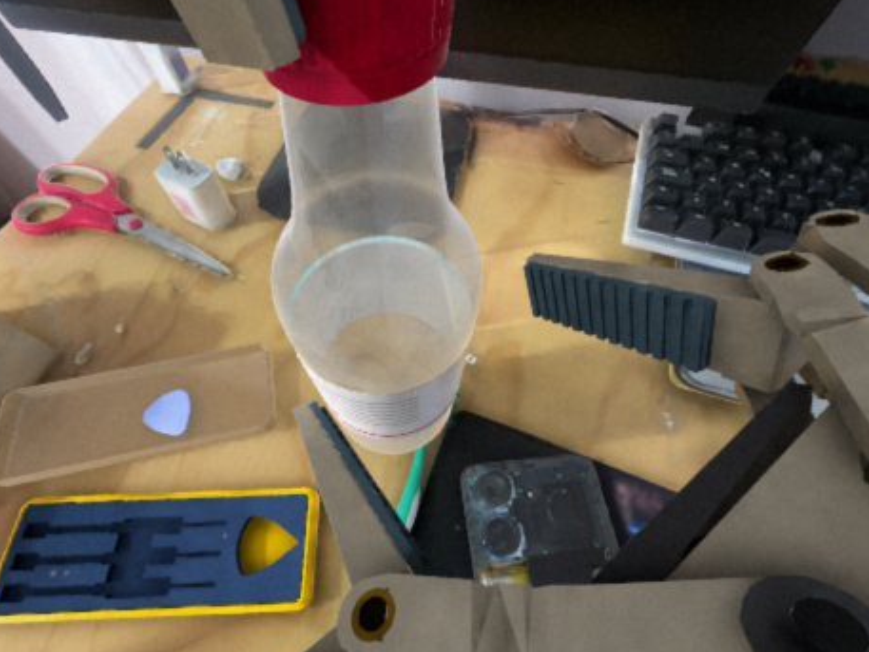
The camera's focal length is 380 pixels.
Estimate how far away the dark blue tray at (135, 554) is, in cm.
20.3
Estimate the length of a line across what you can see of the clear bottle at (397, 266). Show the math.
Actual size ≈ 5.8 cm
Edge pixels: (270, 277), (481, 259)
Apparent size = sqrt((481 - 270)^2 + (277 - 259)^2) = 212 px
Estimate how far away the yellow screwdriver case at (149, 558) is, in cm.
19.5
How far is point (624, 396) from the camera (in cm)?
25.8
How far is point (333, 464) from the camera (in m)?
0.079
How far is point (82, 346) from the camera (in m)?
0.276
